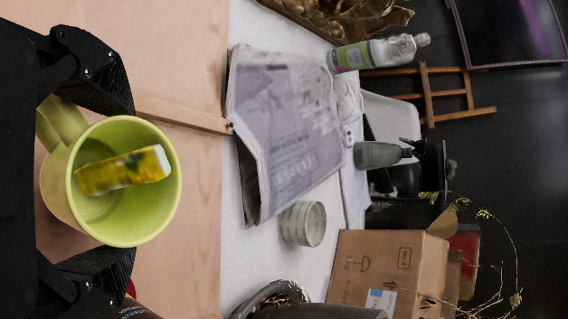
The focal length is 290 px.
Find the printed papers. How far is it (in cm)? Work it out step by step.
Position in the image: (285, 112)
Opposite edges: (270, 50), (298, 200)
Apparent size = sqrt((298 - 270)^2 + (200 - 50)^2) = 153 px
Real size ≈ 26.7 cm
Distance = focal length * real size / apparent size = 290 * 26.7 / 153 = 50.6 cm
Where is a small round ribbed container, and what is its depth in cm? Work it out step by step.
Position in the image: (310, 229)
Opposite edges: (302, 199), (302, 245)
Apparent size = 245 - 199 = 46 px
Real size ≈ 7.9 cm
Distance = focal length * real size / apparent size = 290 * 7.9 / 46 = 49.8 cm
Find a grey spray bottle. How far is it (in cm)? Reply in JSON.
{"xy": [366, 160], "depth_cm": 76.0}
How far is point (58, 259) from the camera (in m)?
0.231
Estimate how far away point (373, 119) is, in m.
1.636
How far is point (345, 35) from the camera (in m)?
0.756
